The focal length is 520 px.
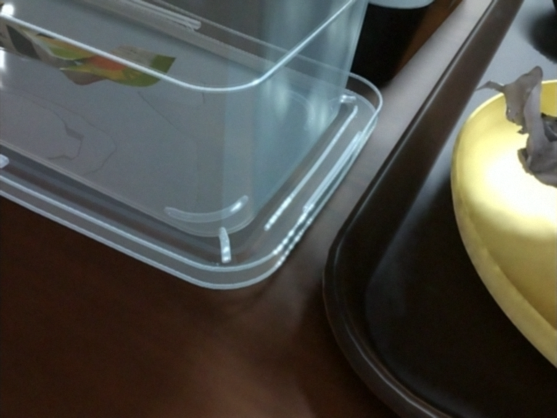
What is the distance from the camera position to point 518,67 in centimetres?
29.9

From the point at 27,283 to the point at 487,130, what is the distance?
0.635 ft

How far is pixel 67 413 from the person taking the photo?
145mm

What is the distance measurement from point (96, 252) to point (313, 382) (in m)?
0.09

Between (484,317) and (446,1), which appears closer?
(484,317)

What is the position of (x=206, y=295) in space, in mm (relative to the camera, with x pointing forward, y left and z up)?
(176, 24, -29)

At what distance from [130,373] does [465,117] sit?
0.19 m

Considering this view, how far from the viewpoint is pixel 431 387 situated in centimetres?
15.5

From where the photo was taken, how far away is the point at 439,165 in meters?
0.23

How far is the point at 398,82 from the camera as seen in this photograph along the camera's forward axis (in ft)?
0.93

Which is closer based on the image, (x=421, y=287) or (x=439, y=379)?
(x=439, y=379)

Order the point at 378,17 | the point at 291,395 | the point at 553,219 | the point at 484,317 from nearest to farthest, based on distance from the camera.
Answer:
the point at 291,395 < the point at 484,317 < the point at 553,219 < the point at 378,17

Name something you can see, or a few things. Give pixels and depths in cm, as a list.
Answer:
- crumpled tissue (518, 102): 17.8 cm

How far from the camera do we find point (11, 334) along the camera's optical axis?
6.30 inches

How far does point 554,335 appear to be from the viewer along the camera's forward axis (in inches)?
5.61

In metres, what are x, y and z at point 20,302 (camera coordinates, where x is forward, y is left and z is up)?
(0.168, 0.083, -0.030)

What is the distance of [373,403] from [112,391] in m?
0.08

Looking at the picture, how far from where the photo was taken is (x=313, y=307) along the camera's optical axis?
0.579 feet
